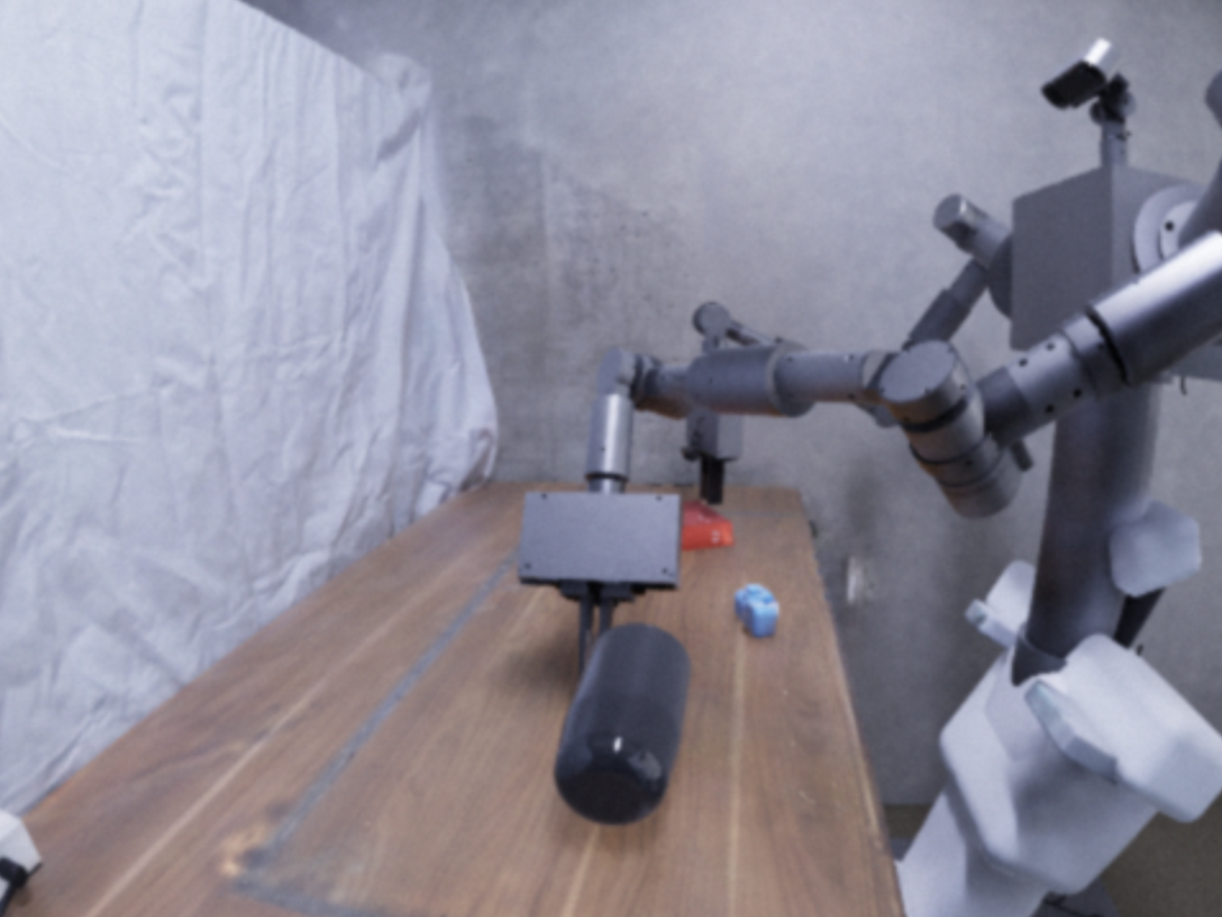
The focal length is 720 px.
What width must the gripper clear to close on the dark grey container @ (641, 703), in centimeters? Measured across, the dark grey container @ (641, 703) comes to 8.8cm.
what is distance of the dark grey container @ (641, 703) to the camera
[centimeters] The scene depth at the dark grey container @ (641, 703) is 51.8cm.
